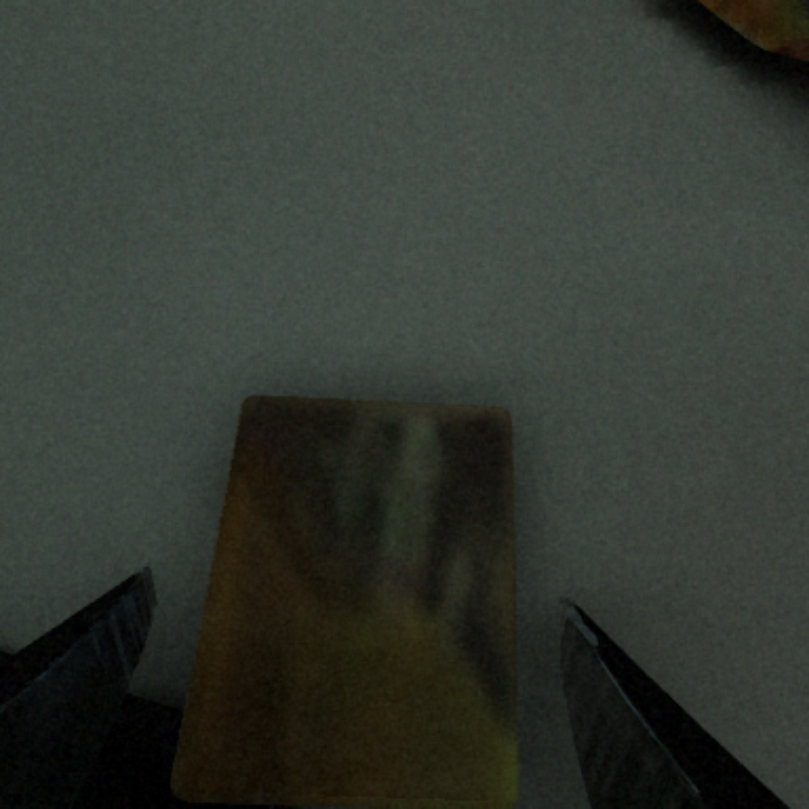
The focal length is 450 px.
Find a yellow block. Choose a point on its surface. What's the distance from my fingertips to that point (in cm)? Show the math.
Where the fingertips would meet: at (357, 611), depth ≈ 9.9 cm
Yellow block: at (363, 529), depth ≈ 9.3 cm
Forward = object depth − fingertip depth = 9.3 − 9.9 = -0.6 cm
Right of the fingertips ≈ 0.2 cm
Down from the fingertips ≈ -2.0 cm
Straight-line distance = √(forward² + right² + down²) = √((-0.6)² + 0.2² + (-2.0)²) = 2.1 cm
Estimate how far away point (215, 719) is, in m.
0.079
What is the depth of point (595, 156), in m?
0.137
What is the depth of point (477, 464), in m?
0.099
